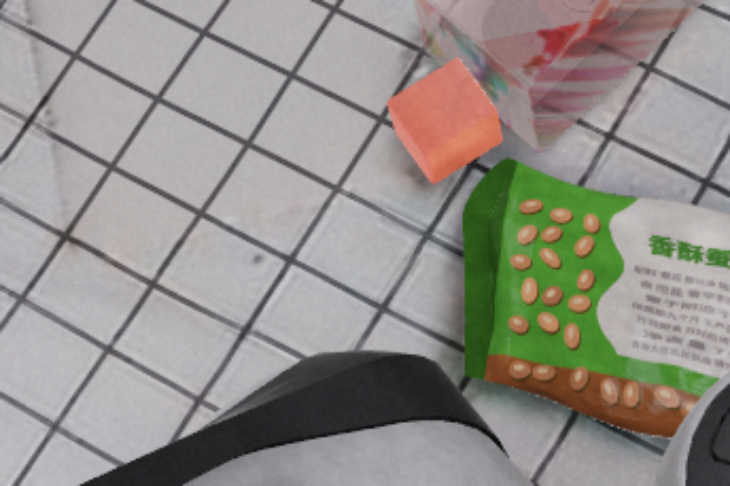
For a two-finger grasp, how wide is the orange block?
4.3 cm
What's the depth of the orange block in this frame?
81.9 cm
